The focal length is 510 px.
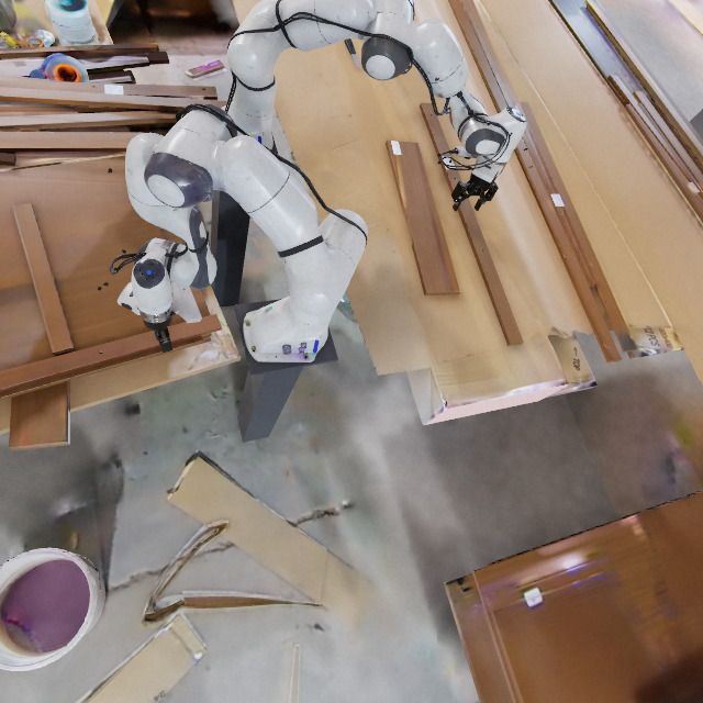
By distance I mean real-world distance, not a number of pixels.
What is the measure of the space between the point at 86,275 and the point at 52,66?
888 mm

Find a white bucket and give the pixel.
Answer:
(60, 601)

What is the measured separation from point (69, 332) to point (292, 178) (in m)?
0.87

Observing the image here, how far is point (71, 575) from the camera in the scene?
1665 millimetres

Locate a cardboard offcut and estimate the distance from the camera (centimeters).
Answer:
[242,515], 203.4 centimeters

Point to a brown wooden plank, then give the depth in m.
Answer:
[498,303], 1.561 m

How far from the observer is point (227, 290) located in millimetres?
2261

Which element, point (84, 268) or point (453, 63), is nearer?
point (453, 63)

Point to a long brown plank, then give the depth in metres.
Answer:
(547, 212), 2.022 metres

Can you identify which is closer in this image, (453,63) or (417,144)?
(453,63)

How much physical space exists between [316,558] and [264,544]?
22.1 centimetres

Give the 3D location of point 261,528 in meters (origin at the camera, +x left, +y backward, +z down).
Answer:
(0.360, -2.033, 0.714)

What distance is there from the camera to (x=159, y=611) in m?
1.82

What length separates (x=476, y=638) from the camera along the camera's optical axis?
1.65 metres

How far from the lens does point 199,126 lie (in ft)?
2.93

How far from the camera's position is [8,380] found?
4.259 feet

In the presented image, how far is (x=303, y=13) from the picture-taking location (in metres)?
1.13

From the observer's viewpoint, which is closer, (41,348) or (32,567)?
(41,348)

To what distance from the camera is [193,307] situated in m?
1.33

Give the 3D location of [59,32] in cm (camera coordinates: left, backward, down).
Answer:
(108.4, -187.7, -118.6)

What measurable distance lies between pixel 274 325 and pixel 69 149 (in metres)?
1.00
